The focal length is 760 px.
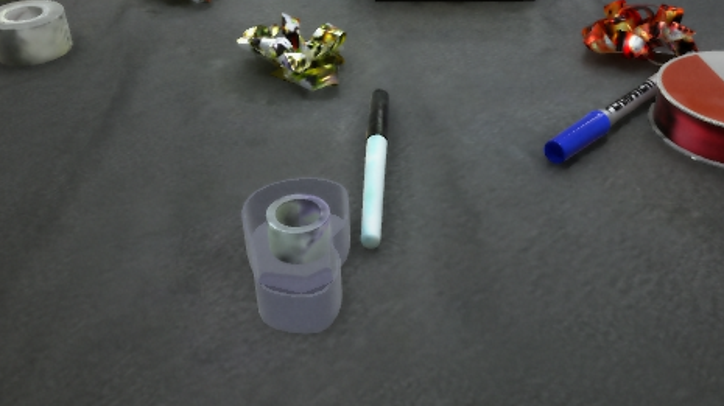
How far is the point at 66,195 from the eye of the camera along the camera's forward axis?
15.54 inches

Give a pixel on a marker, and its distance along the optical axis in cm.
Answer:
[617,114], 43.6 cm

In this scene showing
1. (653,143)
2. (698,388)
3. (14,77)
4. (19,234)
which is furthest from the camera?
(14,77)

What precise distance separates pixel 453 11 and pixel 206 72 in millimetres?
202

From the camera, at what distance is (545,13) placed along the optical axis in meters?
0.58

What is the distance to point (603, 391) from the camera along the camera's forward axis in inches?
11.41

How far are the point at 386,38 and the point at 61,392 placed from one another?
350 mm

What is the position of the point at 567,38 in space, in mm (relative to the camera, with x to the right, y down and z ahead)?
(149, -120, 547)

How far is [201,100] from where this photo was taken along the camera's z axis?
1.574ft

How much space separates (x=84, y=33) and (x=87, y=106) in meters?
0.12

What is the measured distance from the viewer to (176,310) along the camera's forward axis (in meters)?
0.33

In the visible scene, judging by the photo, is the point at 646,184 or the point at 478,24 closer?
the point at 646,184

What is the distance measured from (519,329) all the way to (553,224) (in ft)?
0.25

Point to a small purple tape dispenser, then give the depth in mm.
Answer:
(307, 241), 342 mm

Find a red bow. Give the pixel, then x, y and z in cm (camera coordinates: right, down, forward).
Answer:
(631, 25), at (18.8, -12.4, 52.4)

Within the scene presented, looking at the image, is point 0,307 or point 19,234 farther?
point 19,234

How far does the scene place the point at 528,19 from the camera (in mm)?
574

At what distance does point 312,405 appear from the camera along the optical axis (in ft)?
0.94

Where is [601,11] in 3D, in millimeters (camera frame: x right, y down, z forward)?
(187, -149, 584)

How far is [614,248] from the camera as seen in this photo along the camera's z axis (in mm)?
357
